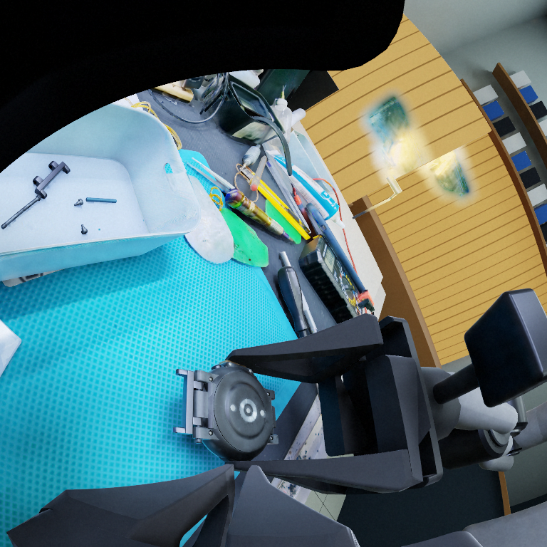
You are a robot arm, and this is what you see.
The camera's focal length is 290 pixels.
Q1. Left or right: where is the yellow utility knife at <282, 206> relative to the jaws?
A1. Right.

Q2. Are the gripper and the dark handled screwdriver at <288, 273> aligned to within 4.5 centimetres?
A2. Nope.

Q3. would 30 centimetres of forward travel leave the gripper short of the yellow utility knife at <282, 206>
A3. Nope.

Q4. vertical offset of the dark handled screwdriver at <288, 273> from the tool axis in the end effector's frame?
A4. 10.1 centimetres up.

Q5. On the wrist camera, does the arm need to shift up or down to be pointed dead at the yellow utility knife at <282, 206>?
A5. Up.

